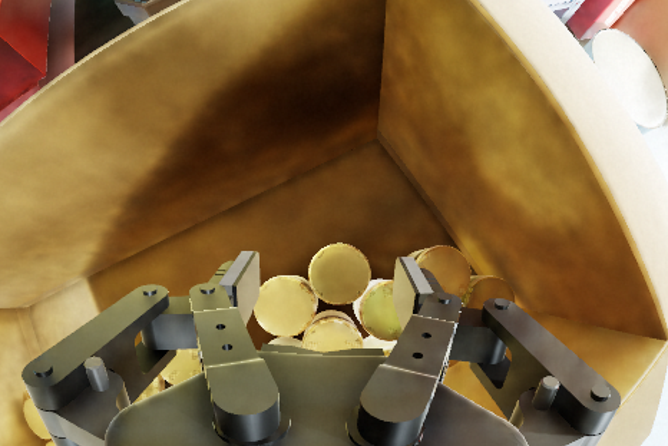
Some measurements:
whats the distance gripper tips -> the point at 370,231
In millimeters, please. Number only. -> 216
Do we move right or left to line up with the point at 278,218? -> left
Does the point at 69,45 sit on the left-hand side of the gripper in this picture? -> yes
Estimate how much forward motion is left before the fingertips draw even with the point at 69,45. In millimeters, please. Number only. -> 184
What distance along the pointing axis separates the jaws from the point at 278,218, in millimeters? Number only. -> 211
